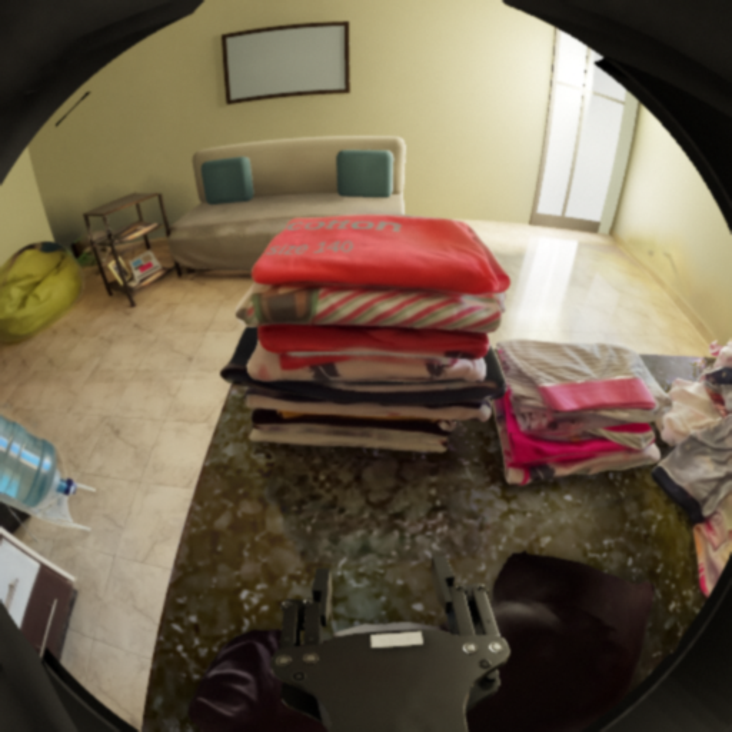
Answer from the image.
range the folded magenta garment located at (631, 433) to the point at (273, 305) (millimetres)	422
viewer distance to the pale pink shirt located at (685, 421) (millimetres)	386
viewer distance to the grey shorts located at (698, 465) (millimetres)	346
the folded magenta garment located at (631, 433) camera depth (millimetres)	366
distance from the point at (300, 383) to the grey shorts located at (698, 465) (millimetres)	519
camera-to-point at (356, 278) distance (millimetres)	289
